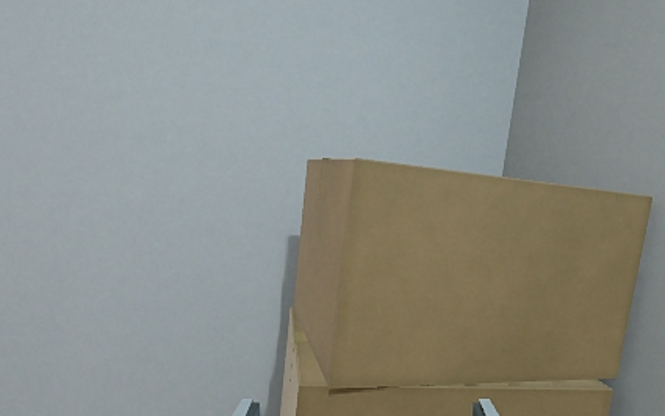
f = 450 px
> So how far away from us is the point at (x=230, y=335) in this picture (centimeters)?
Roughly 109.0 cm.
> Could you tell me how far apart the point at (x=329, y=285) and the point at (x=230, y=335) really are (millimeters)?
Roughly 566 mm.
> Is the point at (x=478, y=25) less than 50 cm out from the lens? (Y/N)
N.
